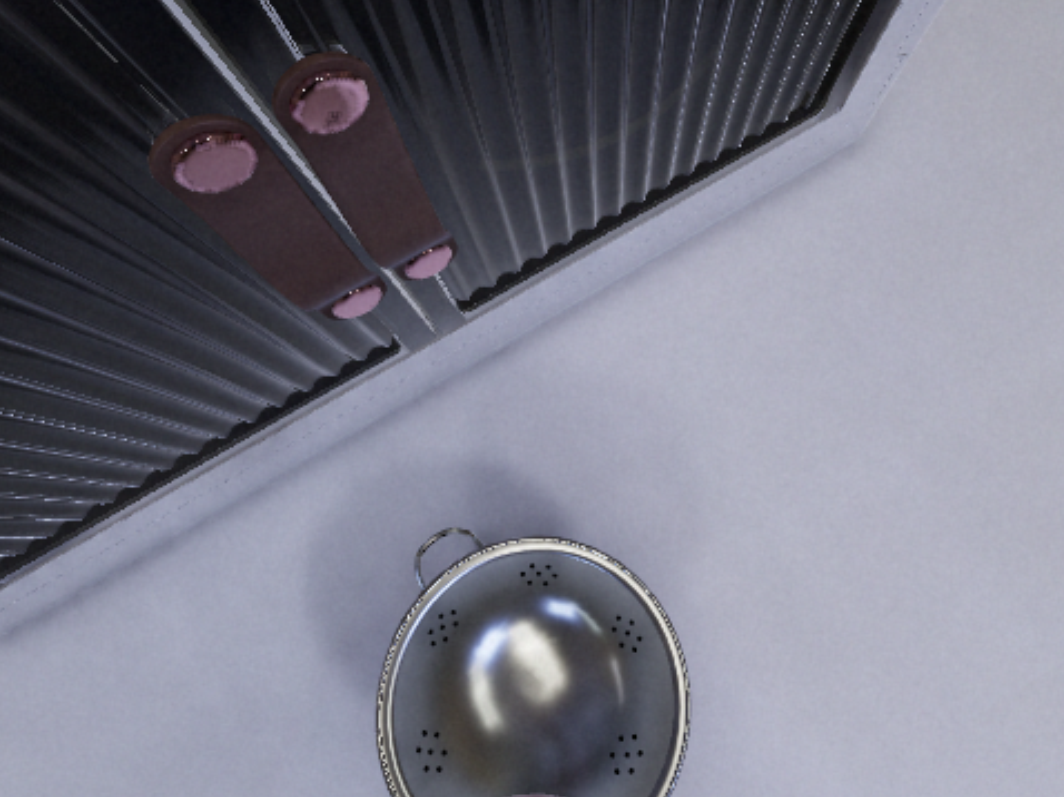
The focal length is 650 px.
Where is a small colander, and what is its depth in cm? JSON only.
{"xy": [473, 662], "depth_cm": 24.1}
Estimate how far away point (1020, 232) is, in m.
0.31
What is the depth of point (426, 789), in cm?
20.8
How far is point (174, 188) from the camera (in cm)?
12.5
